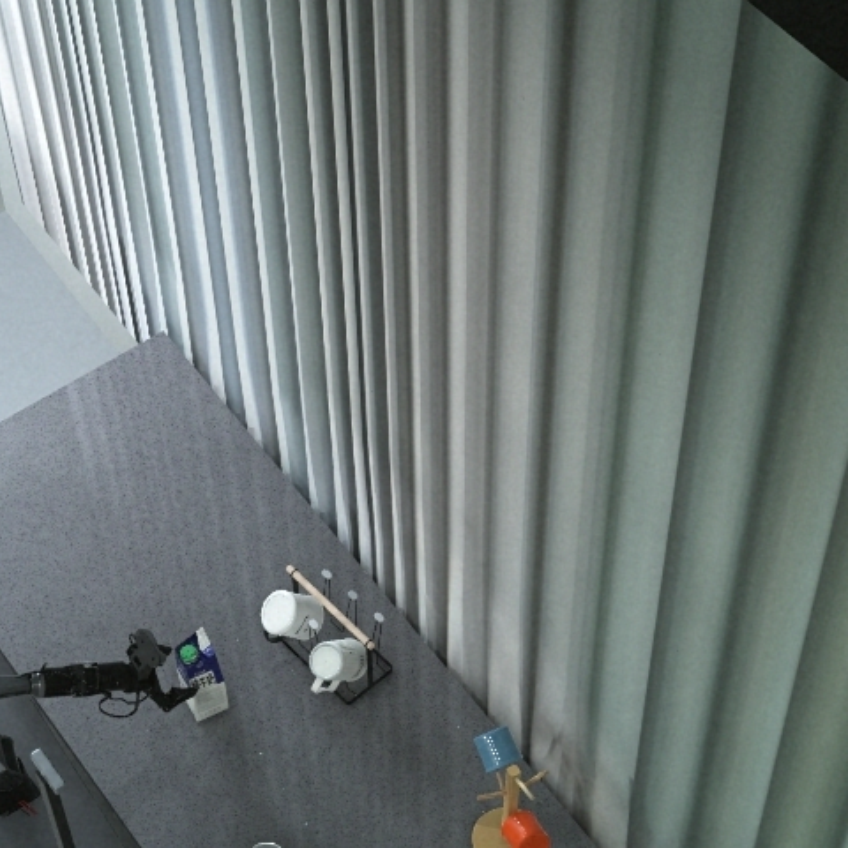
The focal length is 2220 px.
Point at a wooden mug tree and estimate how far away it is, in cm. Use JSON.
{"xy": [488, 825], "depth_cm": 422.7}
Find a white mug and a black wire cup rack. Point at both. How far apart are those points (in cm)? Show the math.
White mug: at (295, 617), depth: about 438.7 cm
Black wire cup rack: at (355, 631), depth: about 432.6 cm
Offset across the image: about 11.6 cm
Depth offset = 438.7 - 432.6 = 6.1 cm
Distance = sqrt(offset across the image^2 + depth offset^2) = sqrt(11.6^2 + 6.1^2) = 13.1 cm
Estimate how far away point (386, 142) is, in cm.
349.9
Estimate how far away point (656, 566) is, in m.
3.38
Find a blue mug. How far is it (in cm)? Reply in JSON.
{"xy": [495, 757], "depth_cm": 400.8}
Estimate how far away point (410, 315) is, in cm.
376.0
